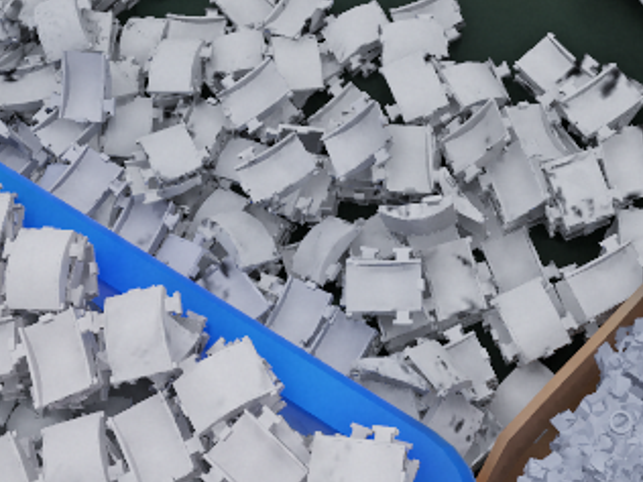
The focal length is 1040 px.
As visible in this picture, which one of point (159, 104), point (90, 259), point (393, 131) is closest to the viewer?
point (90, 259)

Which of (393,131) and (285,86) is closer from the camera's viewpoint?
(393,131)

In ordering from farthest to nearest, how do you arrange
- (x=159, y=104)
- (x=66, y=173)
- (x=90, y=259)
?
(x=159, y=104), (x=66, y=173), (x=90, y=259)

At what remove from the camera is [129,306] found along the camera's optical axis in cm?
36.5

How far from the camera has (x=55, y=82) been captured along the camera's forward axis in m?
0.506

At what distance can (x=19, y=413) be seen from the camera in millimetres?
399

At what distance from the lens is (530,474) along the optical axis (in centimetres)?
36.8

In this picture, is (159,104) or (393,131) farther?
(159,104)

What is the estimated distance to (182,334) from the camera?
367 millimetres

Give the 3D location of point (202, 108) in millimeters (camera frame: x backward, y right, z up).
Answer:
(-491, -55, 62)

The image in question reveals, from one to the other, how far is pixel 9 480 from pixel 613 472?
212mm

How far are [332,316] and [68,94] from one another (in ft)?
0.527

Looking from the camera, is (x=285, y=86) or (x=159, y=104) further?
(x=159, y=104)

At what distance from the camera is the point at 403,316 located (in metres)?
0.411

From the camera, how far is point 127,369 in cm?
36.0

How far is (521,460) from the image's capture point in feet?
1.367

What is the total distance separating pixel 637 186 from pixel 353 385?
0.513 feet

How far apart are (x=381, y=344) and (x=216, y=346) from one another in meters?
0.096

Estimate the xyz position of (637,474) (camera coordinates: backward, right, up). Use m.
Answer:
(-0.362, 0.112, -0.083)

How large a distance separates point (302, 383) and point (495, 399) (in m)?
0.093

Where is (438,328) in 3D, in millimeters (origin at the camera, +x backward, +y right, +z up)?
(-433, 49, -36)

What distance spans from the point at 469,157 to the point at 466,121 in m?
0.016

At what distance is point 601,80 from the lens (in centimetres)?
44.5
